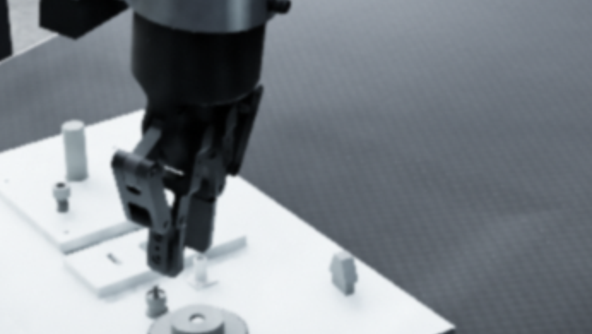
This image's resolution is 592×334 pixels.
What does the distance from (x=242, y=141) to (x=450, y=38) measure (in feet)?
1.563

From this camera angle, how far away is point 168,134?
3.008 ft

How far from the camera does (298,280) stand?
3.545ft

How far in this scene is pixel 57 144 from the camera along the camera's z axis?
4.114ft

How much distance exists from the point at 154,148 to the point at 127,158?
1.8cm

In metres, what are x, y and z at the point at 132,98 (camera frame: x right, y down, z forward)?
(-0.134, -0.056, 1.341)

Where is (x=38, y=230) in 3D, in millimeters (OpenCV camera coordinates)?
(-179, 44, 1135)

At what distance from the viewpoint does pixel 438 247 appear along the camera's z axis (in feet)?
3.708

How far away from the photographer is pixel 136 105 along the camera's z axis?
133.0cm

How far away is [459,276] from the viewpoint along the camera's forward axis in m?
1.094

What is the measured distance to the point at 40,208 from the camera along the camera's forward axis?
1.151 metres

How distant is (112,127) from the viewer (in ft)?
4.197
